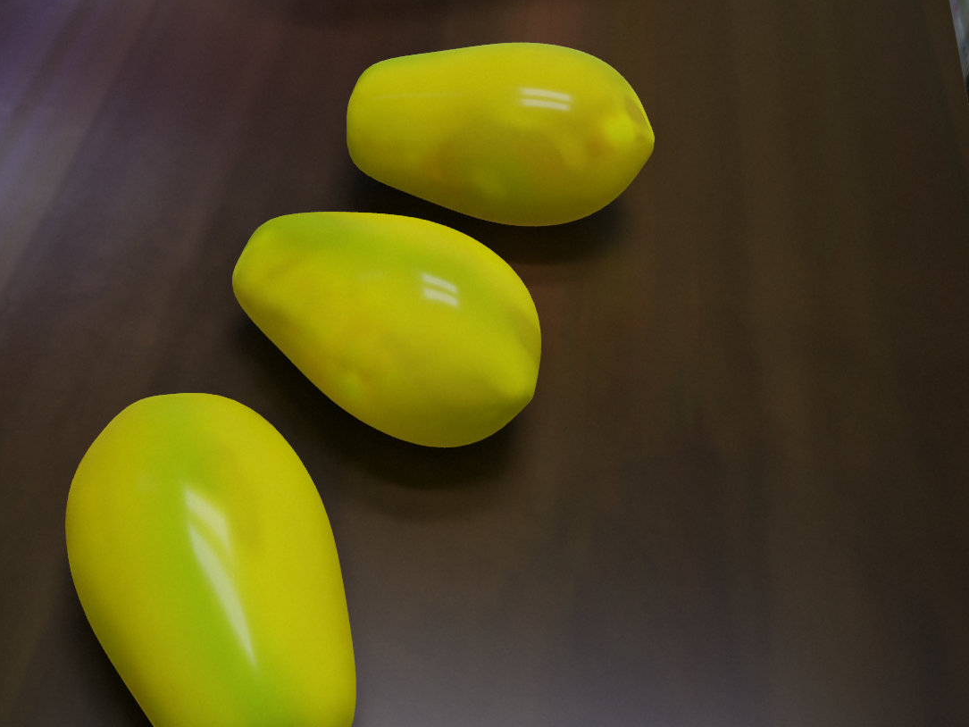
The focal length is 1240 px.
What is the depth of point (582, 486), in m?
0.39
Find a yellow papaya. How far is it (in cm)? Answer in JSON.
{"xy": [434, 126], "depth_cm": 43.4}
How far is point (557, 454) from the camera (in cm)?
39.8
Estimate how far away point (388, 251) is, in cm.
36.8
